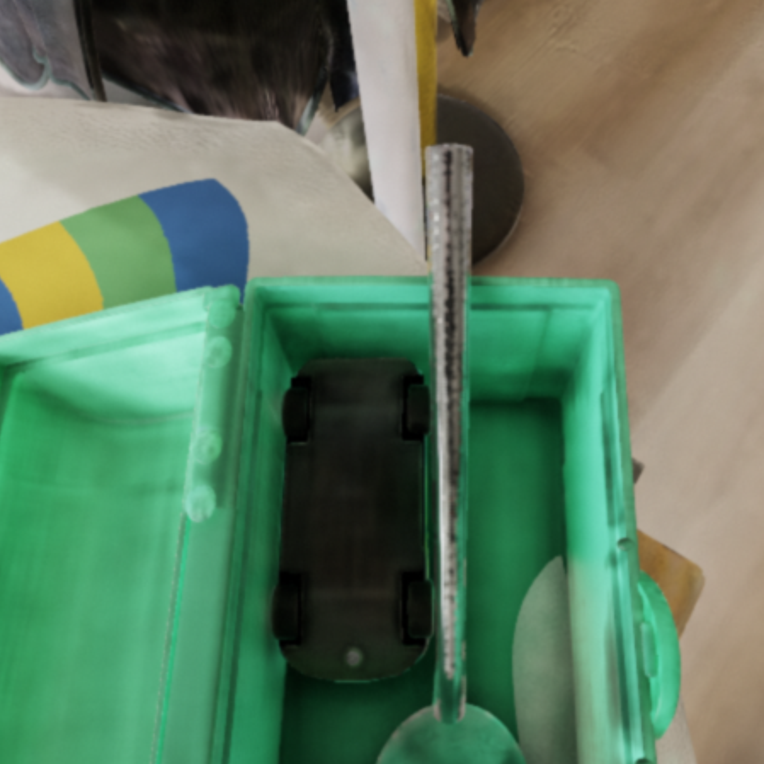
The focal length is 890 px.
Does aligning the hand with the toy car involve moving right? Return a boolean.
False

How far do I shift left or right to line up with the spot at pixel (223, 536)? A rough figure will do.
Left 4 centimeters.

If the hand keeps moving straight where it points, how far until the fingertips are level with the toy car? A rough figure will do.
~11 centimeters.

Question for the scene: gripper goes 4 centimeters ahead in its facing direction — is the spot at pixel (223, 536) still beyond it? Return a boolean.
True

